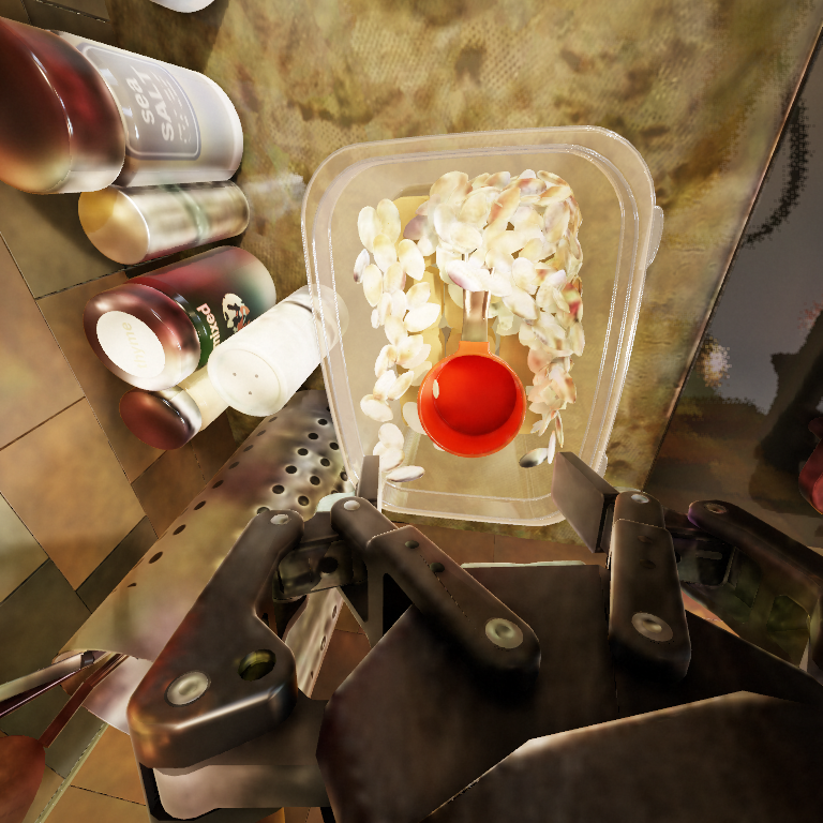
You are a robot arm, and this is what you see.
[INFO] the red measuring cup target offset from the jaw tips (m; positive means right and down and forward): [0.015, -0.011, 0.066]
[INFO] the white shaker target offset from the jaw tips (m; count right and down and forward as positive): [-0.091, -0.037, 0.023]
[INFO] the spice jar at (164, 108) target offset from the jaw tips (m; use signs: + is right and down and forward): [-0.114, -0.137, 0.033]
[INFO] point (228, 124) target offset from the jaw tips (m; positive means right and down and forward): [-0.104, -0.146, 0.074]
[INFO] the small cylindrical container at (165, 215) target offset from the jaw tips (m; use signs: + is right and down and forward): [-0.121, -0.100, 0.035]
